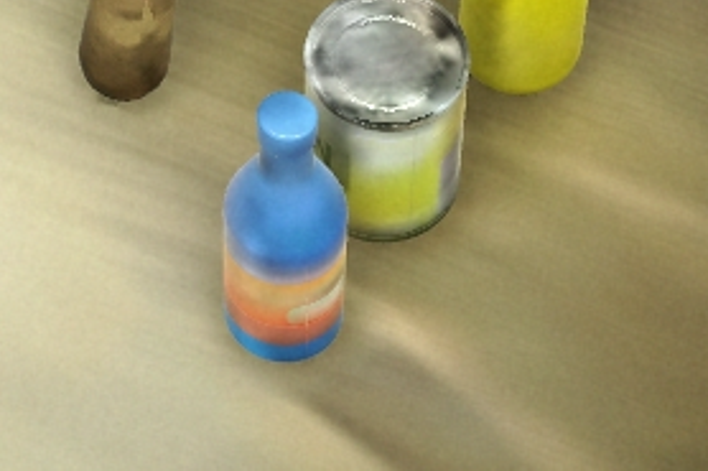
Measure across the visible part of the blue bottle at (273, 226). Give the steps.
True span ≈ 3.3 cm
Edge pixels: (224, 226), (345, 226)
Span in the image = 345 - 224 = 121 px
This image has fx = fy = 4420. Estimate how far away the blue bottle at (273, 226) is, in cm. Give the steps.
Distance from the camera = focal length × true span / span in the image = 4420 × 3.3 / 121 = 120.5 cm
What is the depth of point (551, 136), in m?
1.272
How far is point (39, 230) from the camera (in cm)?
126.1
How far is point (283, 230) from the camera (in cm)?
117.6
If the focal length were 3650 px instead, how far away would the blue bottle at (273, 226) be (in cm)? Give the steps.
Distance from the camera = focal length × true span / span in the image = 3650 × 3.3 / 121 = 99.5 cm
